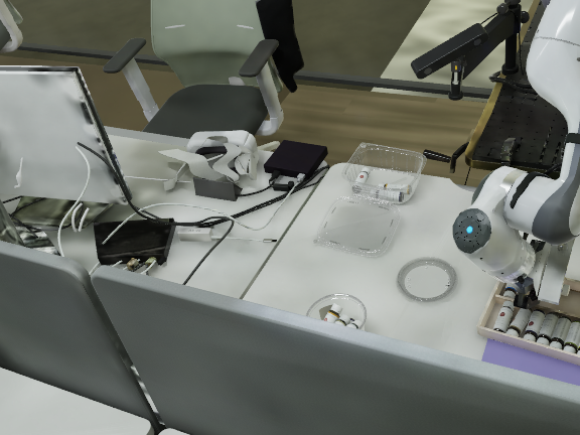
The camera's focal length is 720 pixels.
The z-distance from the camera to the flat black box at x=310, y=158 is 1.86 metres.
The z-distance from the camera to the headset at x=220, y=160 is 1.83 metres.
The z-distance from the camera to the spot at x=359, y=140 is 3.17 metres.
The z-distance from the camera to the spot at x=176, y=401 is 1.27 metres.
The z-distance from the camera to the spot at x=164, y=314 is 1.08 metres.
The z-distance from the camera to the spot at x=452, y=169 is 1.78 metres.
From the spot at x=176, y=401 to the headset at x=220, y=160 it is 0.73 metres.
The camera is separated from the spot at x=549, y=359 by 1.30 metres.
